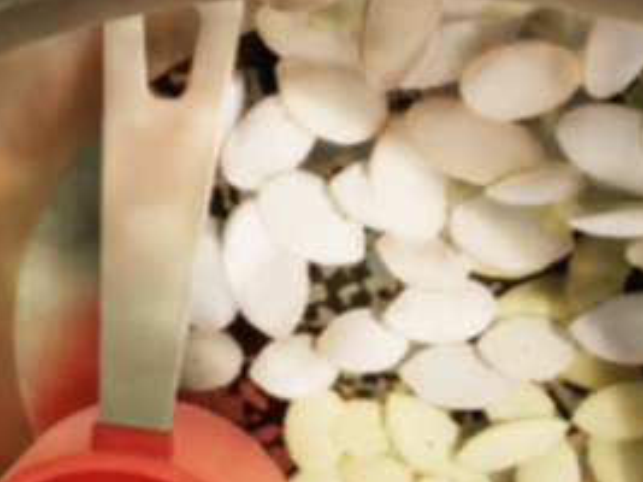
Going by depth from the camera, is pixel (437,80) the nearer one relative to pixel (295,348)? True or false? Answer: true
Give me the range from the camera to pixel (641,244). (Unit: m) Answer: 0.170 m
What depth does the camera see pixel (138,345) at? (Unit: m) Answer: 0.171 m
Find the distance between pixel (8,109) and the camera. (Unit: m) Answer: 0.175 m
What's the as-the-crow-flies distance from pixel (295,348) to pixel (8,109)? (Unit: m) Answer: 0.055 m
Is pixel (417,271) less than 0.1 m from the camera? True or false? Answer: false
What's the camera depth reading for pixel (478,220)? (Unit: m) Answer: 0.174 m
